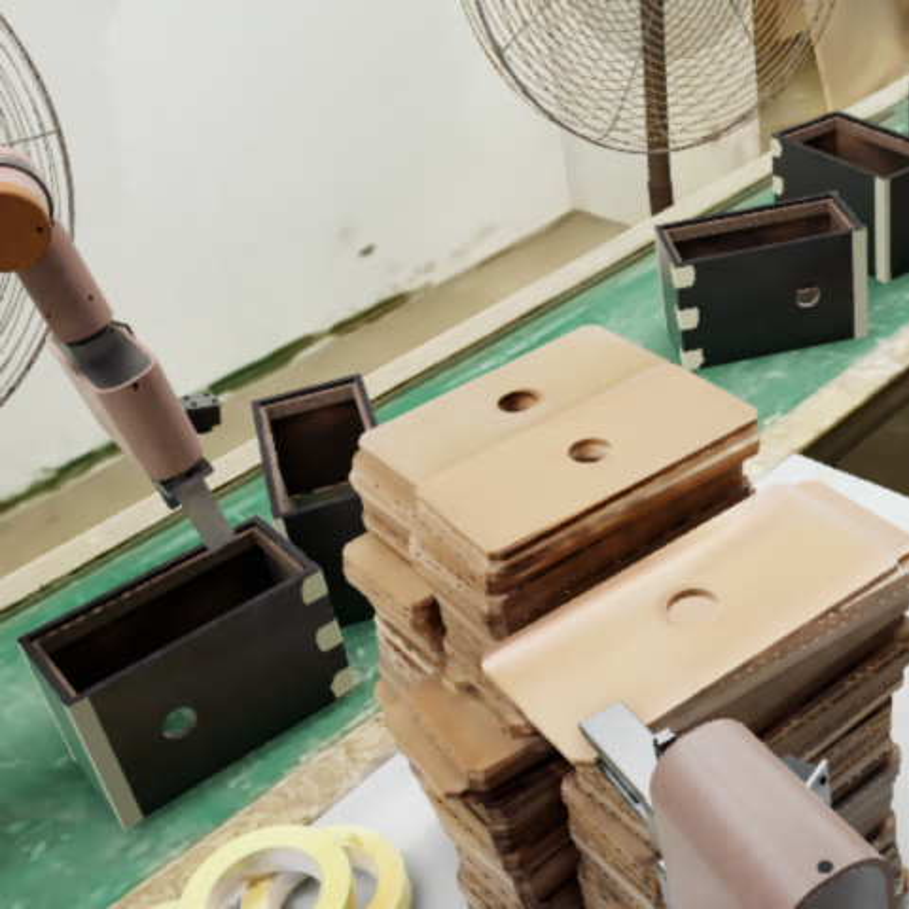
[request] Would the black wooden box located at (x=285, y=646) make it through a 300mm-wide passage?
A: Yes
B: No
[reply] A
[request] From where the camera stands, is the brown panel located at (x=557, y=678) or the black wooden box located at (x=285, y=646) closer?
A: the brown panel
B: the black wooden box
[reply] A
